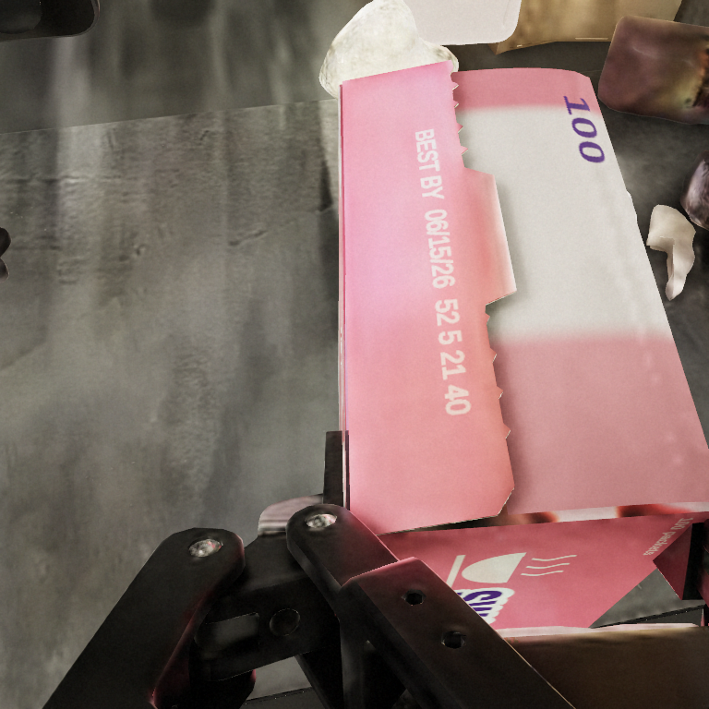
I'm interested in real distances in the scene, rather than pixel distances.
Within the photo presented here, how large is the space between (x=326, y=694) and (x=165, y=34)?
0.561 meters

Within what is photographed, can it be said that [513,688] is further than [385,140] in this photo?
No

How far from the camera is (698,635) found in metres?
0.094

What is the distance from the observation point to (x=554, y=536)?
13.0 centimetres

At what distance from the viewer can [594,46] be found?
563 mm

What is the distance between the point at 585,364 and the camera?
137 millimetres

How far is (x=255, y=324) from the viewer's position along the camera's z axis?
15.93 inches

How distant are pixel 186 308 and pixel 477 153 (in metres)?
0.272

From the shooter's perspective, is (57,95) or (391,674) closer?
(391,674)

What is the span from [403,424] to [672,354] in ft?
0.186

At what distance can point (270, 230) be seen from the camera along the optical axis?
0.446 meters

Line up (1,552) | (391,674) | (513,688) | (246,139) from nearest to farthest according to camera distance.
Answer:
(513,688)
(391,674)
(1,552)
(246,139)

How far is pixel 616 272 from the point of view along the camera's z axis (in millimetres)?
150

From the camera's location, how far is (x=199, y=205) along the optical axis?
0.457 meters

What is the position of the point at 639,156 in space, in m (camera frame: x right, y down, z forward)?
(0.195, -0.136, 0.491)

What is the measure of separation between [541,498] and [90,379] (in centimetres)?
31.2

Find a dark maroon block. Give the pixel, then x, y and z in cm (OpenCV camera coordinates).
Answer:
(638, 75), at (19.1, -18.8, 48.2)

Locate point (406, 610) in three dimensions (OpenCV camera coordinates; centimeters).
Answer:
(0.7, 3.2, 9.0)
